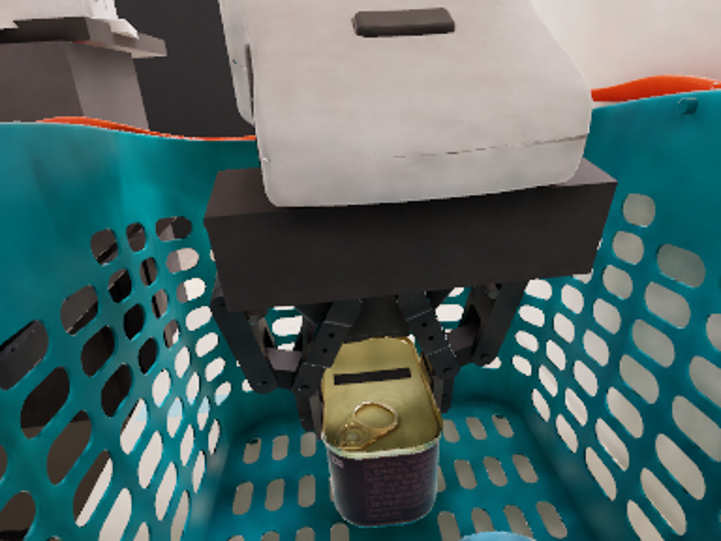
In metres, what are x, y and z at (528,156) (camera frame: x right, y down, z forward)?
(0.031, -0.021, 0.087)

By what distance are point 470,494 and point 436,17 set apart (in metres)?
0.24

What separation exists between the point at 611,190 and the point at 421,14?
0.06 m

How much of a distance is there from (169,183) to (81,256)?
90 millimetres

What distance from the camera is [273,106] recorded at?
81mm

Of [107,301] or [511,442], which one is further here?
[511,442]

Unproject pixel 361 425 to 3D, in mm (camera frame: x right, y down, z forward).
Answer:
(0, 72, 217)

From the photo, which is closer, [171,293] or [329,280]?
[329,280]

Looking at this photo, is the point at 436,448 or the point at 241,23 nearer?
the point at 241,23

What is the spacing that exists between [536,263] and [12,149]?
162 millimetres

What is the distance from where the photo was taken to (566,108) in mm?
84

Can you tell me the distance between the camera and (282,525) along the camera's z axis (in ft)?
0.80

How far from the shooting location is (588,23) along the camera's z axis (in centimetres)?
26.6

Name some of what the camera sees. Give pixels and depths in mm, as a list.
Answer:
- teal basket (25,213): 151 mm

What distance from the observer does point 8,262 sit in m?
0.14

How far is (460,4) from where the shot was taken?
10.5 centimetres

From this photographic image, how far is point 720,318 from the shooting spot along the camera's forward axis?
198 millimetres

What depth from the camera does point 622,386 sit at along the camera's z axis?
20.9 centimetres
